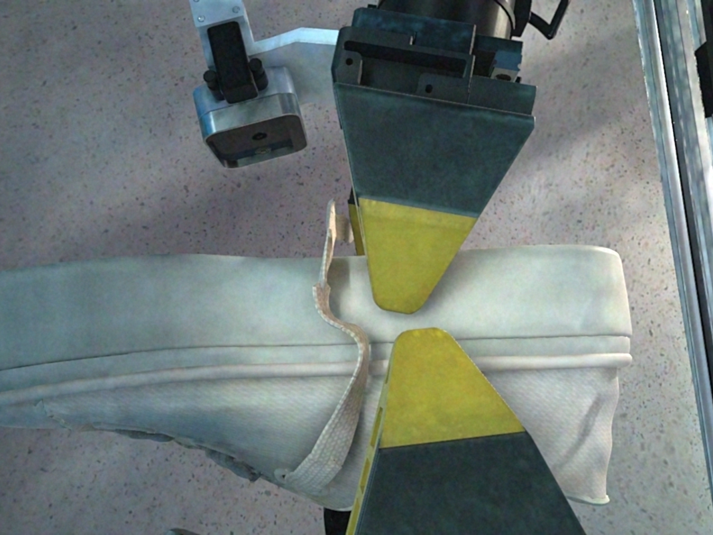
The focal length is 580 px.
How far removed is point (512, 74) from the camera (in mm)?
199

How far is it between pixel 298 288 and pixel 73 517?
36.1cm

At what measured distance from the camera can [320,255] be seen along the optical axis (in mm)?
485

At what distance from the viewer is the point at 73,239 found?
47.4 centimetres

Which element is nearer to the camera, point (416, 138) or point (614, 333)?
point (416, 138)

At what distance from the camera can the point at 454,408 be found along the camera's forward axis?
0.456ft

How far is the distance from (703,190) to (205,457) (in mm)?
487

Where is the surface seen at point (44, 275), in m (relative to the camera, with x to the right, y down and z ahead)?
(-0.095, 0.003, 0.174)

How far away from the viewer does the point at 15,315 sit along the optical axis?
0.568 ft

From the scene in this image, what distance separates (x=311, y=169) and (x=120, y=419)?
1.131 feet

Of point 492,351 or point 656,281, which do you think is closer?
point 492,351

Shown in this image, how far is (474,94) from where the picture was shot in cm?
17.6

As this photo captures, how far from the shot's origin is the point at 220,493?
44.3 cm

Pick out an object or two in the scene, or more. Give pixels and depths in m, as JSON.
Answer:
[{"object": "shoelace", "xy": [330, 451], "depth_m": 0.178}]

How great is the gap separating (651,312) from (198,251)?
1.269 ft

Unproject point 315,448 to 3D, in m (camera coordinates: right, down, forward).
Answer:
(-0.013, 0.055, 0.177)

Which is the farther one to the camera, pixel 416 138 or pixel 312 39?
pixel 312 39

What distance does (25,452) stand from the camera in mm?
439
